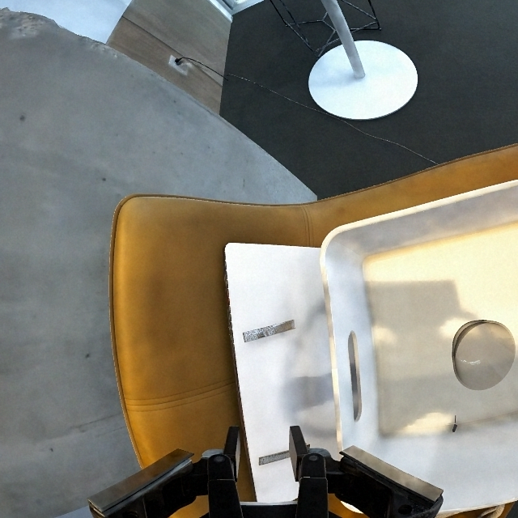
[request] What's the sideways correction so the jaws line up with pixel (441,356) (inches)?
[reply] right: 9.3 in
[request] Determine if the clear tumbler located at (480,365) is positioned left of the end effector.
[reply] no
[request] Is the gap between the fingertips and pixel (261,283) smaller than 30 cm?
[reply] yes
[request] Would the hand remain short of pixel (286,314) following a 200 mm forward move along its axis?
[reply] no
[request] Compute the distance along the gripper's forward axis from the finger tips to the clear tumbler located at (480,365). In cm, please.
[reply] approximately 6.9 cm
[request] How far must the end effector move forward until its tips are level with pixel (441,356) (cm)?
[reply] approximately 11.7 cm
